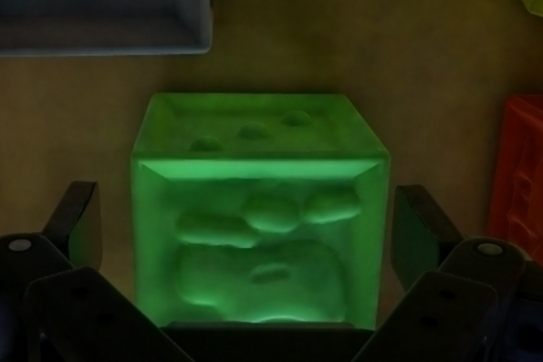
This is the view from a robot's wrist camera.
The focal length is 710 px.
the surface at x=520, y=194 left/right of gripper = right
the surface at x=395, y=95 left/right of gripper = right
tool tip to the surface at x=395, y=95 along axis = 2.4 cm
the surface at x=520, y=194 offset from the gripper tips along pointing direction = 1.1 cm
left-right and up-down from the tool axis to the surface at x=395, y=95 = right: 4.2 cm; up: 2.5 cm
